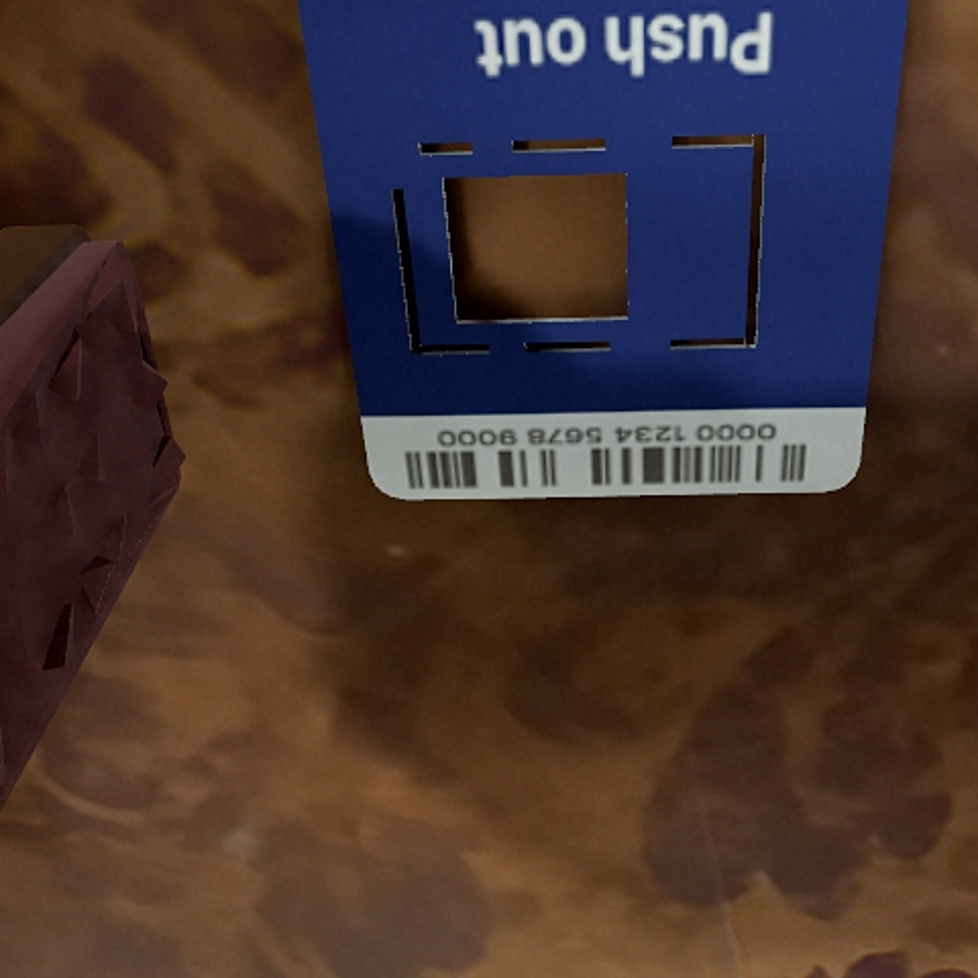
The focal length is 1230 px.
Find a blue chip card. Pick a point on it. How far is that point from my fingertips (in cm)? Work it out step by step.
Where the fingertips would meet: pixel (634, 355), depth ≈ 7.5 cm
Blue chip card: pixel (779, 386), depth ≈ 10.5 cm
Ahead = object depth - fingertip depth = 10.5 - 7.5 = 3.0 cm
Right of the fingertips ≈ 1.3 cm
Down from the fingertips ≈ -0.1 cm
Distance = sqrt(ahead^2 + right^2 + down^2) = sqrt(3.0^2 + 1.3^2 + (-0.1)^2) = 3.3 cm
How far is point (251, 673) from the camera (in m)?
0.128
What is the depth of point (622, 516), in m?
0.116
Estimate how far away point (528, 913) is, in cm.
14.7
